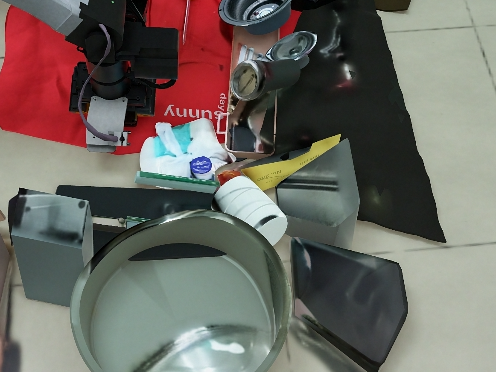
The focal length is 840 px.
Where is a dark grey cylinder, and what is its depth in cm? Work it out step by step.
Location: (256, 80)
Edges: (230, 86), (297, 62)
Apparent size = sqrt((297 - 230)**2 + (86 - 62)**2) = 71 px
Actual size ~ 11.1 cm
Distance = focal length * actual size / apparent size = 840 * 11.1 / 71 = 131.3 cm
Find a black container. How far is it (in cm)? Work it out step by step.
Location: (364, 286)
Edges: (293, 294), (404, 322)
Apparent size = sqrt((404 - 293)**2 + (322 - 294)**2) = 114 px
Actual size ~ 15.2 cm
Distance = focal length * actual size / apparent size = 840 * 15.2 / 114 = 112.0 cm
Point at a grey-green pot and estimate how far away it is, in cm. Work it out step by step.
Location: (189, 303)
Edges: (73, 290), (291, 290)
Apparent size = 291 - 73 = 218 px
Actual size ~ 27.2 cm
Distance = focal length * actual size / apparent size = 840 * 27.2 / 218 = 104.8 cm
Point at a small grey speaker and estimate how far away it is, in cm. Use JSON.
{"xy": [300, 40], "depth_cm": 132.8}
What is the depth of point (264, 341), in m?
1.120
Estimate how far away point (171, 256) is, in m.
1.174
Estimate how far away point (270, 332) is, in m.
1.125
